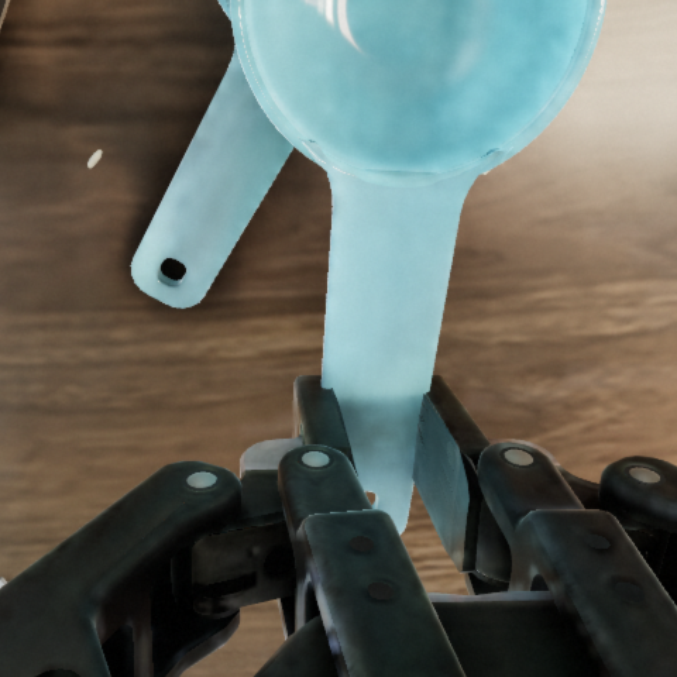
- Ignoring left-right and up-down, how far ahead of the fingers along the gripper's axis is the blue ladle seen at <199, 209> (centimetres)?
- About 4.8 centimetres
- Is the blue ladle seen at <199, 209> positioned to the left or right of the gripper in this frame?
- Left
